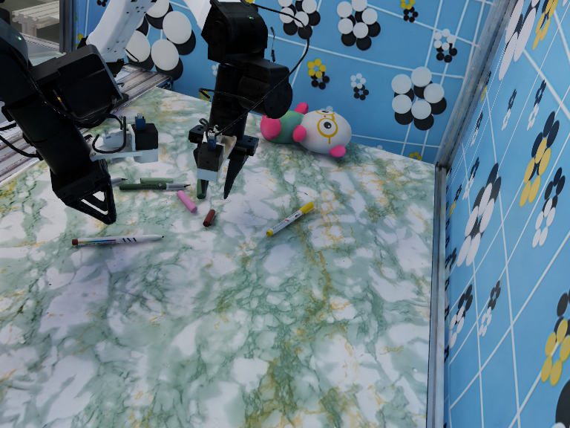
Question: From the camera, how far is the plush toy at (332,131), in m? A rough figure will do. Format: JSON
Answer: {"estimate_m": 1.22}

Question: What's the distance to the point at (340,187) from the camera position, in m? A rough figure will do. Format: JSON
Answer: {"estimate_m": 1.14}

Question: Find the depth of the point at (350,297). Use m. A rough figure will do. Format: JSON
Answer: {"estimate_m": 0.84}

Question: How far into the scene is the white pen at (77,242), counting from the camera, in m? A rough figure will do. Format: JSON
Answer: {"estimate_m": 0.82}

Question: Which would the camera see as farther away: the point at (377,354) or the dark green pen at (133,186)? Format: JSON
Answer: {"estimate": "dark green pen at (133,186)"}

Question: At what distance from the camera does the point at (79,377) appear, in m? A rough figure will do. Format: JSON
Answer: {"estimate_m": 0.63}

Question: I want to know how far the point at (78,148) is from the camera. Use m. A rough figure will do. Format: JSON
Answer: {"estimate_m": 0.72}

